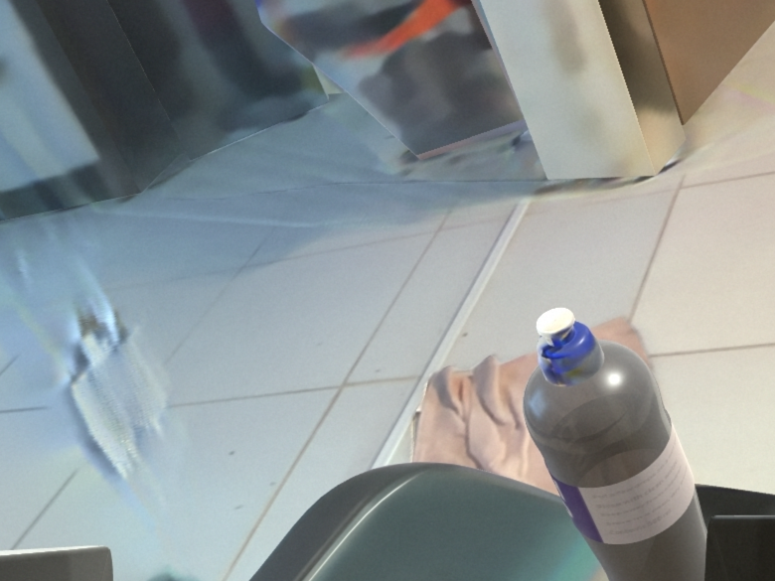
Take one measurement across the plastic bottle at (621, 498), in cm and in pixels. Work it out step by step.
Real size ≈ 5.6 cm
Edges: (571, 520), (691, 470)
Size in the image = √((691 - 571)² + (520 - 470)²) = 130 px
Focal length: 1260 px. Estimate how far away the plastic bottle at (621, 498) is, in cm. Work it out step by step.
Distance = focal length × real size / size in the image = 1260 × 5.6 / 130 = 54.3 cm
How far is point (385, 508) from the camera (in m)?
0.609
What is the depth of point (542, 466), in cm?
143.0
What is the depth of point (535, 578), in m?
0.657
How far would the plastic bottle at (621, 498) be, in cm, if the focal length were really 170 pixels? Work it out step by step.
Distance = focal length × real size / size in the image = 170 × 5.6 / 130 = 7.3 cm
